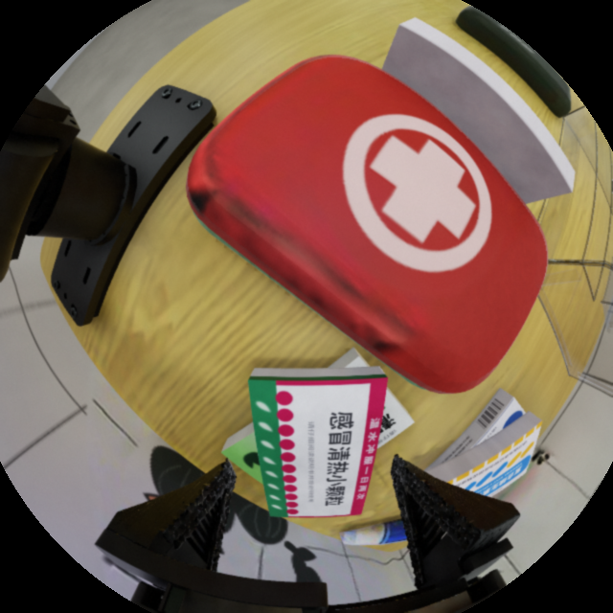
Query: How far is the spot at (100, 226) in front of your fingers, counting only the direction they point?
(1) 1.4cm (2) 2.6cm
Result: (1) 1.4cm
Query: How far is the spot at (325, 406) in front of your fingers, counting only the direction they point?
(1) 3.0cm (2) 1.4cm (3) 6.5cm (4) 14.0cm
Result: (2) 1.4cm
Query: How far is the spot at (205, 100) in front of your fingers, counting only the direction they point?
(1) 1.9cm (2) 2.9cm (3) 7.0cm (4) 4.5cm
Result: (2) 2.9cm
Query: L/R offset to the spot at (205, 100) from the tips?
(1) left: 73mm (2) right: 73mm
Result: (1) left: 73mm
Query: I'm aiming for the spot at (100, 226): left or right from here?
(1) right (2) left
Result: (2) left
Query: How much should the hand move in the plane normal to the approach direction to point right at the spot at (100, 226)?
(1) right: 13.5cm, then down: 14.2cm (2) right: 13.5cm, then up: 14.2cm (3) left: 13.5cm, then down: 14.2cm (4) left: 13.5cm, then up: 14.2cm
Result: (4) left: 13.5cm, then up: 14.2cm
